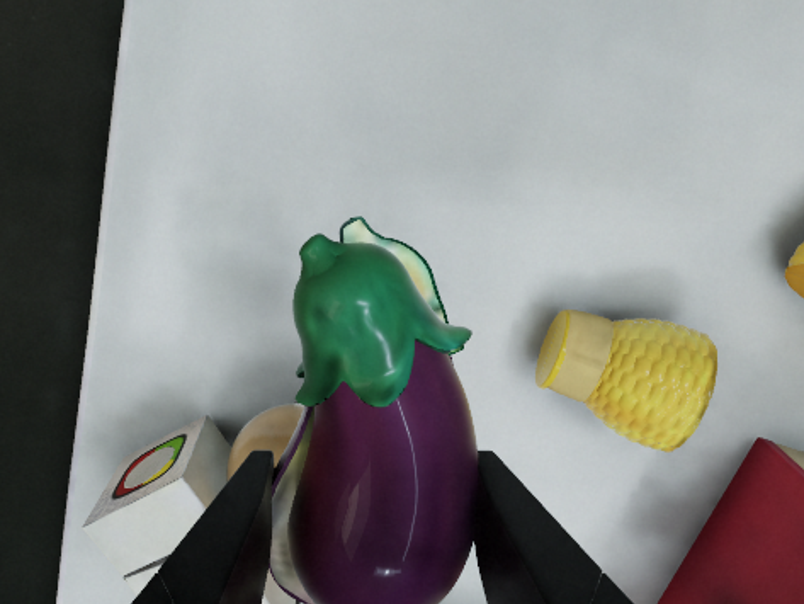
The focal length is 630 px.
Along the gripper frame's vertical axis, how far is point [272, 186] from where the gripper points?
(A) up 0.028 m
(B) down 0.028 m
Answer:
(A)
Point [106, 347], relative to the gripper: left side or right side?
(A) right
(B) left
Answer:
(B)
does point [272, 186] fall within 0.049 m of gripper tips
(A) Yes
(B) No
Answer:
(B)
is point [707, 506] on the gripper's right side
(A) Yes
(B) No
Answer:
(A)
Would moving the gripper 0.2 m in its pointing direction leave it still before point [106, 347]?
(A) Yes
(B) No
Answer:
(B)
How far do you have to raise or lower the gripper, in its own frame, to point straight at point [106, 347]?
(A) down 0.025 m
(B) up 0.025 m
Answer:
(A)
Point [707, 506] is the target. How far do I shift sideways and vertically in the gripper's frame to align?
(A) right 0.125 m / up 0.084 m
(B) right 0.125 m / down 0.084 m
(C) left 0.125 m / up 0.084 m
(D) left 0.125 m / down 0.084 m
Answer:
(B)
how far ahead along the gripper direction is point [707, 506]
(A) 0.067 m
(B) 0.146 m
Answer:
(A)
